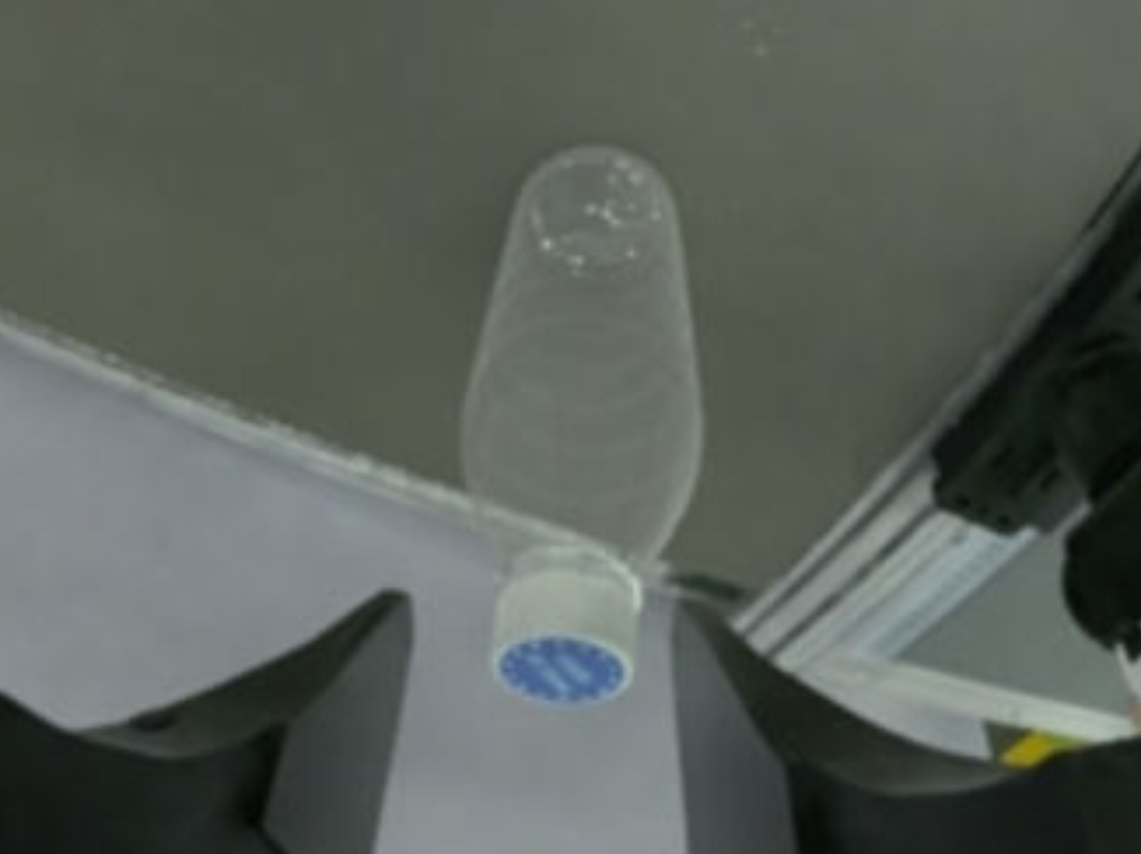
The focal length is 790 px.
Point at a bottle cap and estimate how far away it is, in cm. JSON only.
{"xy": [575, 631], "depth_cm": 14.8}
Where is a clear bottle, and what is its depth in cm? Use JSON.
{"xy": [607, 334], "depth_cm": 19.5}
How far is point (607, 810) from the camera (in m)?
0.412
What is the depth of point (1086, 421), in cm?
28.1
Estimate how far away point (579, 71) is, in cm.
28.8
